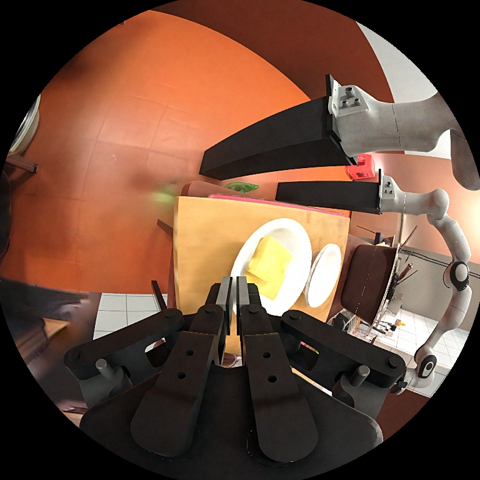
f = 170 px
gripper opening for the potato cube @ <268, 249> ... 3.0 centimetres
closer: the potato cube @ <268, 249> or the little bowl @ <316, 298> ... The potato cube
